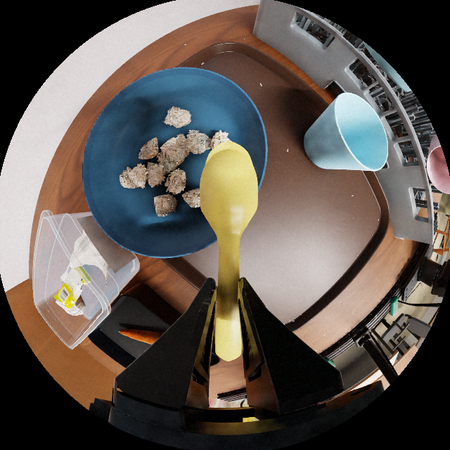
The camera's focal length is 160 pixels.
**Question:** Which way, up or down in the wrist camera picture, should the jaws move so they point straight at the light blue cup at (350, 138)?
**Answer:** Up.

**Question:** quick check: the light blue cup at (350, 138) left or right of the tool tip
**Answer:** I'd say right.

**Question:** How far is the light blue cup at (350, 138) beyond where the jaws currently end, along the gripper axis? A rough figure will do.
**Answer:** 10 cm forward.

